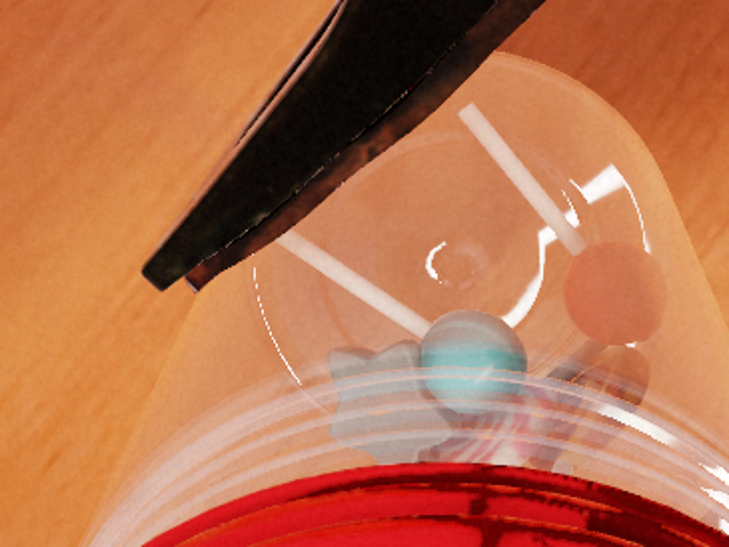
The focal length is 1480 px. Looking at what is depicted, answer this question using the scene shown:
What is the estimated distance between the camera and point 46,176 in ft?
0.831

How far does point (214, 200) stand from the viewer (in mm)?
137

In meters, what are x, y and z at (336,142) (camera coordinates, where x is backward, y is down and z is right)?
(-0.129, -0.011, -0.002)

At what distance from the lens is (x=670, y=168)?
0.243 m

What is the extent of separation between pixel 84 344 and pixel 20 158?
33 millimetres

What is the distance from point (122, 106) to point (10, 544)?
0.076 metres

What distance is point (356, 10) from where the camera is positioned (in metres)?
0.121

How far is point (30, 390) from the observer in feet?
0.834

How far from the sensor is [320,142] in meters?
0.129

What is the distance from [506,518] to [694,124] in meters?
0.172

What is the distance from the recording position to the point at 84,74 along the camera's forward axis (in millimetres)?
253

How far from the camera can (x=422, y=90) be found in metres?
0.123

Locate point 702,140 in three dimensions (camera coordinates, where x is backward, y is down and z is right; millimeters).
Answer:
(-243, -22, 56)

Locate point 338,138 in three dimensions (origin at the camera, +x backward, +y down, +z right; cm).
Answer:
(-12.8, -1.2, -0.2)

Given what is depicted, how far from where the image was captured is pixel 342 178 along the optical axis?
0.131 metres
